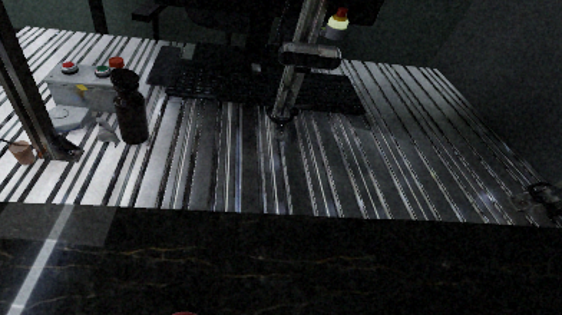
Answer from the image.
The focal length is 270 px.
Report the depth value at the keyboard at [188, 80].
about 59.3 cm
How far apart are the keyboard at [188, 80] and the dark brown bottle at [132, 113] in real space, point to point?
about 22.1 cm
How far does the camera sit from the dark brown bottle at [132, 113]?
about 39.8 cm
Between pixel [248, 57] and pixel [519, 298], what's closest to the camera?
pixel [519, 298]
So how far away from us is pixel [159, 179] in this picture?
about 40.5 cm
